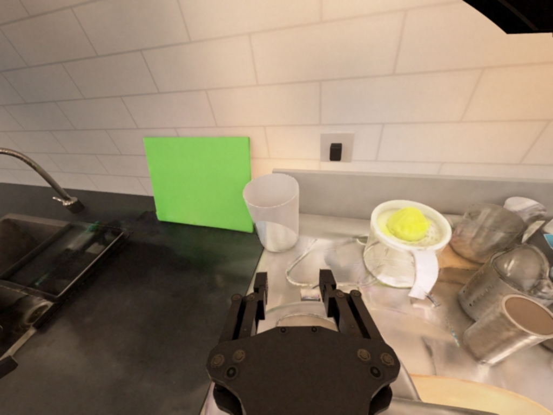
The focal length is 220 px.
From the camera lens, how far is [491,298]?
0.40m

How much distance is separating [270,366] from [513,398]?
1.017ft

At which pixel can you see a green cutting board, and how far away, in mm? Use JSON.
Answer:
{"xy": [191, 175], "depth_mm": 713}

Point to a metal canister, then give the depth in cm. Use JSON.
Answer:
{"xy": [498, 343], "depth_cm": 35.3}

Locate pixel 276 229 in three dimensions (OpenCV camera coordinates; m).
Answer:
(0.001, 0.057, 0.565)

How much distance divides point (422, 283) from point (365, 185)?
0.29 metres

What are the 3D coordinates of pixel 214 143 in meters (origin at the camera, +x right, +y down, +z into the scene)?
(-0.188, -0.195, 0.654)

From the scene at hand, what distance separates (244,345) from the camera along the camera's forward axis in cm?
10.9

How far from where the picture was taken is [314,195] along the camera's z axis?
27.00 inches

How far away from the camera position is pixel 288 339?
0.11m

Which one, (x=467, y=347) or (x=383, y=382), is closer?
(x=383, y=382)

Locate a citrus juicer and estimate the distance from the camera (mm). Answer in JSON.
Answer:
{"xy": [392, 217], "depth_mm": 486}

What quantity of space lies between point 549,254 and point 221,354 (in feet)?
2.37

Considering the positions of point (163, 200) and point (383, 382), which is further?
point (163, 200)

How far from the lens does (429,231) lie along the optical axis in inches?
18.66

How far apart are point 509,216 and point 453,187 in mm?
124

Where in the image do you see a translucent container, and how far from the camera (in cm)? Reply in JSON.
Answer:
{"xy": [268, 203], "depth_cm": 67.6}

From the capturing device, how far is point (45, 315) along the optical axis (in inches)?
22.64

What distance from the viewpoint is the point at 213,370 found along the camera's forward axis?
0.10 m

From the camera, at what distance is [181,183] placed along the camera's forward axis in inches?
28.99

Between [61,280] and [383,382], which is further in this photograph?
[61,280]

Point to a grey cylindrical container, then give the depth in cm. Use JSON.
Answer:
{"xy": [494, 226], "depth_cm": 48.7}
